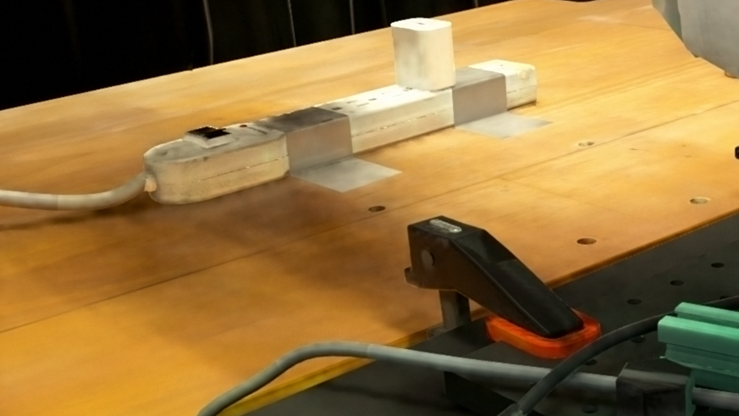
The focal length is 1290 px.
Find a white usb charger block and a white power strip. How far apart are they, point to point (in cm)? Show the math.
White usb charger block: at (431, 61), depth ~ 84.8 cm
White power strip: at (184, 163), depth ~ 74.6 cm
Gap across the image ~ 15.7 cm
Depth gap = 84.8 - 74.6 = 10.2 cm
Straight-line distance = sqrt(gap across the image**2 + depth gap**2) = sqrt(15.7**2 + 10.2**2) = 18.7 cm
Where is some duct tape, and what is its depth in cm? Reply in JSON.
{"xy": [469, 97], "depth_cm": 87.1}
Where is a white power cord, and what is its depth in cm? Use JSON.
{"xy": [68, 201], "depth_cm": 73.8}
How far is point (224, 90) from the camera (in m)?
1.04
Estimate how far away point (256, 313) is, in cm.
58.7
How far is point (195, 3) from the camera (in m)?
1.13
